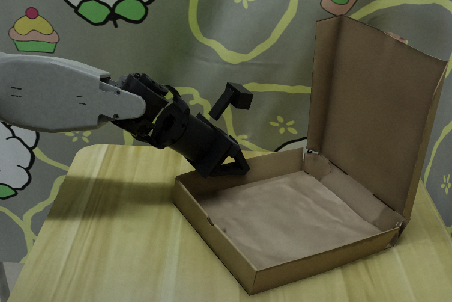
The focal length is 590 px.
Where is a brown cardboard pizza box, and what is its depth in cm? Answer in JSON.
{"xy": [392, 121], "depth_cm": 83.5}
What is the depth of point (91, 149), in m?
1.005
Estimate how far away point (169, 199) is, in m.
0.902
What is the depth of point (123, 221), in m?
0.843
